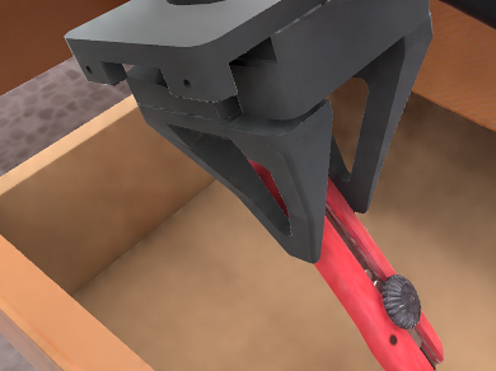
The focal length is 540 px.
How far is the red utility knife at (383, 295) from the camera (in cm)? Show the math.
Real size ≈ 2.9 cm
Opposite edges: (350, 317), (408, 279)
Size in the image = √((408 − 350)² + (317 − 279)²) = 69 px
Depth = focal length × real size / size in the image = 540 × 2.9 / 69 = 22.7 cm
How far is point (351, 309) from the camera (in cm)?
21.2
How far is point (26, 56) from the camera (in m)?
0.852
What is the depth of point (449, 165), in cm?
37.4
